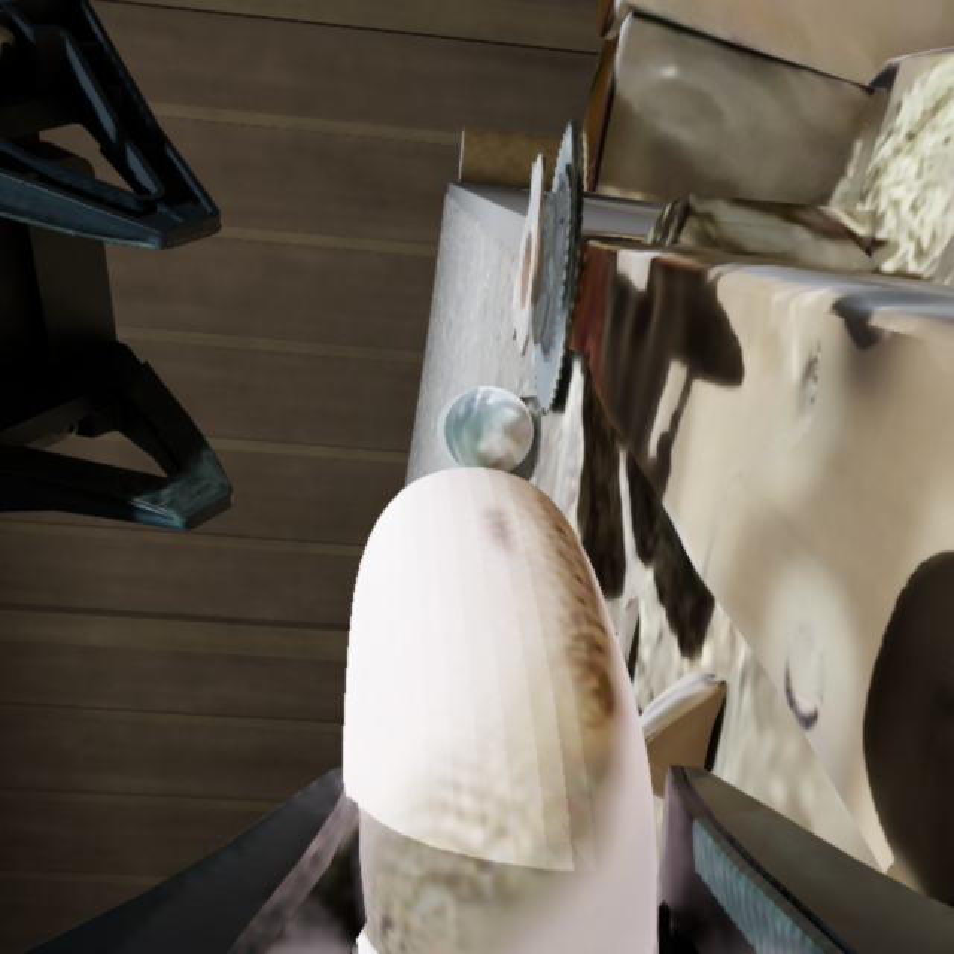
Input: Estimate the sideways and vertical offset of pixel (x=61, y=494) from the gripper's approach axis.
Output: Left 9.4 centimetres; down 1.3 centimetres
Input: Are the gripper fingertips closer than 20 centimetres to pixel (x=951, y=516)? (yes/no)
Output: Yes
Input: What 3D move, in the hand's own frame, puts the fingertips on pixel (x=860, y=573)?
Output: Right 6.3 centimetres; down 1.0 centimetres; forward 8.7 centimetres
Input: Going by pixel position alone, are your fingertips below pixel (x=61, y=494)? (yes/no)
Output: Yes
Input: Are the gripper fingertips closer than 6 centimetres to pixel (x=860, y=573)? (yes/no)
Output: No
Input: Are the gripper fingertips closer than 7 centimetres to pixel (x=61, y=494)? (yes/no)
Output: No
